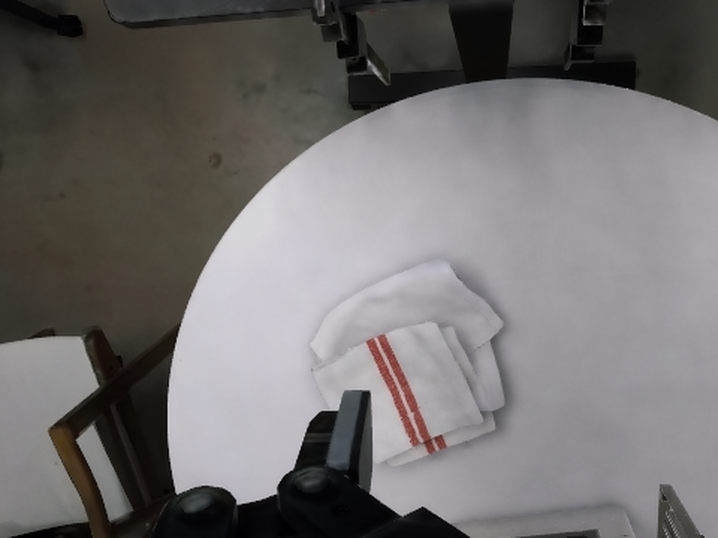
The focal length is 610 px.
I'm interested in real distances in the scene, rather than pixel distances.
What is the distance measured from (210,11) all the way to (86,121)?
125.1 centimetres

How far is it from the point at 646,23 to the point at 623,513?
1.065m

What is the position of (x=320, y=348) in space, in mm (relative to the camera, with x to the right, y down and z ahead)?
(-47, 100, 759)

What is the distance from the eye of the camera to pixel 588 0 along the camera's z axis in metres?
0.432

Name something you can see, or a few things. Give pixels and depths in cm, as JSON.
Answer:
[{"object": "white cloth", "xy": [358, 325], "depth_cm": 74.6}, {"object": "white tea towel", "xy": [415, 410], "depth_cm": 72.9}]

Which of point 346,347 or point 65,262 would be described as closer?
point 346,347

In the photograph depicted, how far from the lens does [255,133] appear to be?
1534mm

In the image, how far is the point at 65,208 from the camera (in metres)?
1.678

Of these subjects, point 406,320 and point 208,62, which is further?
point 208,62

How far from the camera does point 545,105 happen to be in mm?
688

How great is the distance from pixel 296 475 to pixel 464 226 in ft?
2.092

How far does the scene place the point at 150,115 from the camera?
5.215 ft

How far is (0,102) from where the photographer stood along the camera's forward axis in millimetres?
1679

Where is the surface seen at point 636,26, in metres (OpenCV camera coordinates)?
(0.601, -0.526, 1.313)

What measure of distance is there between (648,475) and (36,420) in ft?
3.953

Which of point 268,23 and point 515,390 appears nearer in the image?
point 515,390

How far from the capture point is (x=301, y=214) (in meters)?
0.766

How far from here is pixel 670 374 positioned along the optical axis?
27.18 inches
